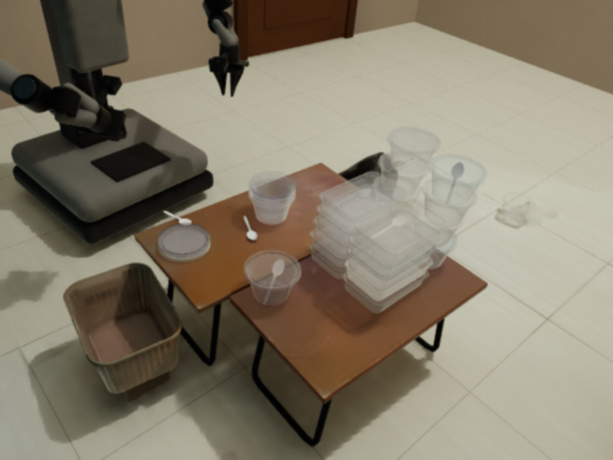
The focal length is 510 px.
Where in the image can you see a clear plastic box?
[352,272]

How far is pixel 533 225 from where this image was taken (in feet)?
6.053

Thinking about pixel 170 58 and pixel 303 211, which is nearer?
pixel 303 211

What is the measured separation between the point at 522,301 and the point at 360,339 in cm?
75.4

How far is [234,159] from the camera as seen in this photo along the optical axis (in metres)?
2.047

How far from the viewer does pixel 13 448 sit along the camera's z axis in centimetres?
107.3

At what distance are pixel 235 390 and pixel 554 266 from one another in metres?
1.120

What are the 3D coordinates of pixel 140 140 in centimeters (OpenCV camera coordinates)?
(-56.9, -30.7, 173.2)

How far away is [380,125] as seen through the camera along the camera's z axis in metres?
2.387

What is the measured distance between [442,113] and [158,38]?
146.7cm

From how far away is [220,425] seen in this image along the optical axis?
1147 mm

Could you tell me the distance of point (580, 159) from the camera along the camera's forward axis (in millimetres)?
2269

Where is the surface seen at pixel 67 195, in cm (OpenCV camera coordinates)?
(-70.1, -10.0, 148.4)

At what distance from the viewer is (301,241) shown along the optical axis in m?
1.241

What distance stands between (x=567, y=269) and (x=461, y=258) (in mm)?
351

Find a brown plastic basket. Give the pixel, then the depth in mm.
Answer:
(125, 312), 1277 mm

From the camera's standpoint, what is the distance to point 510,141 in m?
2.357

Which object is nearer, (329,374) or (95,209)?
(329,374)

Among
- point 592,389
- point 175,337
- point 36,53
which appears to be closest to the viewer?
point 175,337
